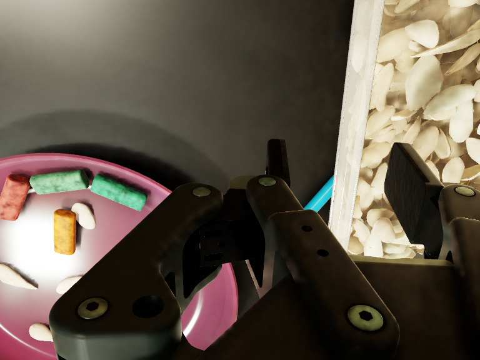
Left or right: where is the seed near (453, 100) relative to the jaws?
Right
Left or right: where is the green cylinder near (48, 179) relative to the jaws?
Left
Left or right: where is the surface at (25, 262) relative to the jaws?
Left
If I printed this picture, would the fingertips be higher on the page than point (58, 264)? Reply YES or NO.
YES
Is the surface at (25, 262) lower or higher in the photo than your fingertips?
Lower
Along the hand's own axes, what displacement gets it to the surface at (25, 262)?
Left by 0.168 meters, down by 0.092 meters and forward by 0.047 meters
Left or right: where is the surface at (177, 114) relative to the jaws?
Left
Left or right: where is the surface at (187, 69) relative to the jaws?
Left
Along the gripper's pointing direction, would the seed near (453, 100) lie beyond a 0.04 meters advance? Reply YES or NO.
NO
